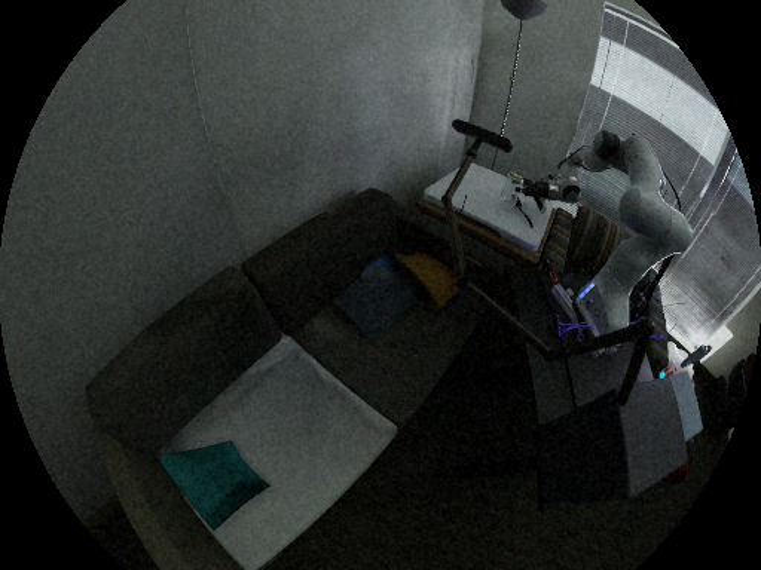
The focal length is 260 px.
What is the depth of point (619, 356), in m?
0.552
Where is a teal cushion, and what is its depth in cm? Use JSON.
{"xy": [204, 483], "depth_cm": 45.1}
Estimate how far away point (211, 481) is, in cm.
46.7
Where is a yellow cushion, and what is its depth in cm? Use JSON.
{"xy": [428, 276], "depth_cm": 99.0}
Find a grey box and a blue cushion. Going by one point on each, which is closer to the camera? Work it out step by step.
Grey box: at (592, 453), depth ≈ 27.5 cm
Blue cushion: at (394, 288), depth ≈ 102.1 cm
Depths: 27.5 < 102.1
Answer: grey box
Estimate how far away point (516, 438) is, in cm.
106.1
